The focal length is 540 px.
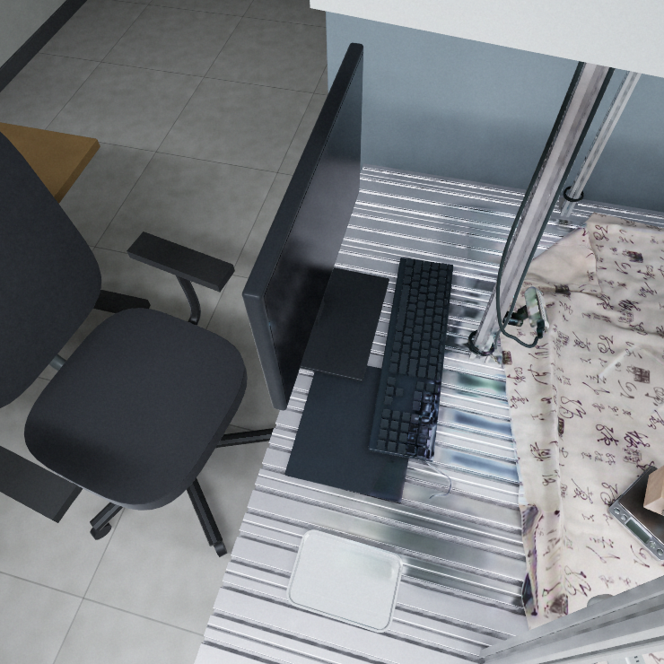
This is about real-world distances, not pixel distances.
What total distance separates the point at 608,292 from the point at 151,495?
43.22 inches

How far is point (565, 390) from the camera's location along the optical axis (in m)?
1.045

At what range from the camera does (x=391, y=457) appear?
98.1 centimetres

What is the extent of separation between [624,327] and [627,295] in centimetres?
8.8

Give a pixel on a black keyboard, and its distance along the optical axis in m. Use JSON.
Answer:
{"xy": [403, 435], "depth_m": 0.982}

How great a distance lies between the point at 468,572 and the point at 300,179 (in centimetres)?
67.5

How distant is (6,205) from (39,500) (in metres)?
0.593

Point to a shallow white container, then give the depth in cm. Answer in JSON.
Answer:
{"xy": [372, 575], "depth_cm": 87.9}

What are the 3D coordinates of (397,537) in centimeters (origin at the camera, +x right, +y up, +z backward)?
(10.9, -34.4, -91.2)

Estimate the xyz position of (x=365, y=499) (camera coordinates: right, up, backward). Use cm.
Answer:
(5.9, -29.1, -94.6)

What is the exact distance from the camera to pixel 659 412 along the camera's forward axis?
101.7cm

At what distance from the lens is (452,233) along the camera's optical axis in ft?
4.145

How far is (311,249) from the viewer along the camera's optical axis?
844 millimetres

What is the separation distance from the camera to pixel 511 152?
1.289 meters

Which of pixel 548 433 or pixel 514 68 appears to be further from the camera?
pixel 514 68

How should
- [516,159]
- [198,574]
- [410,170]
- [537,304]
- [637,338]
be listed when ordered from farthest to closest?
[198,574] → [410,170] → [516,159] → [637,338] → [537,304]

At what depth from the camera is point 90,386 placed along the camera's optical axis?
1376mm

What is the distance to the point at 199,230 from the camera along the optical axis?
7.520 feet

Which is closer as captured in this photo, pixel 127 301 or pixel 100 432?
pixel 100 432
